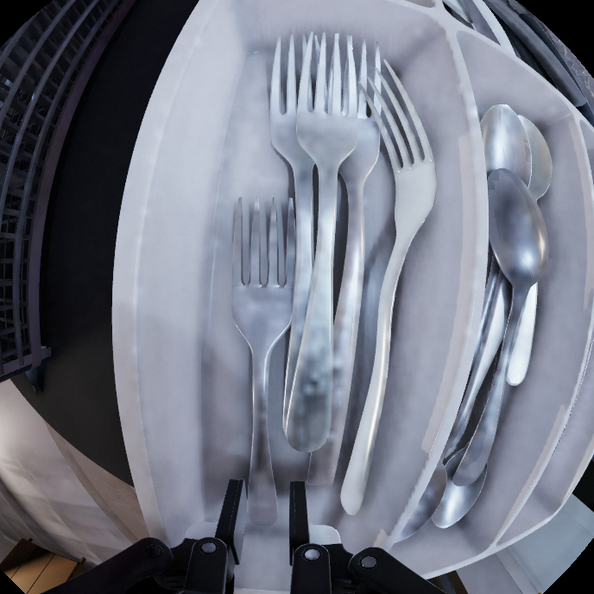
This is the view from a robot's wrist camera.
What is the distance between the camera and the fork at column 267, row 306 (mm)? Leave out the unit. 100
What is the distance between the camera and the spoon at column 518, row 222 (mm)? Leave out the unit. 85
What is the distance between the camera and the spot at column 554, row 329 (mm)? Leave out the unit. 92
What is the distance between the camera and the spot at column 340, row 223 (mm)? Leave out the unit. 101
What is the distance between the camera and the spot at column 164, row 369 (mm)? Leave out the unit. 73
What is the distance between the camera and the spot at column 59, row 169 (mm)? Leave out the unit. 92
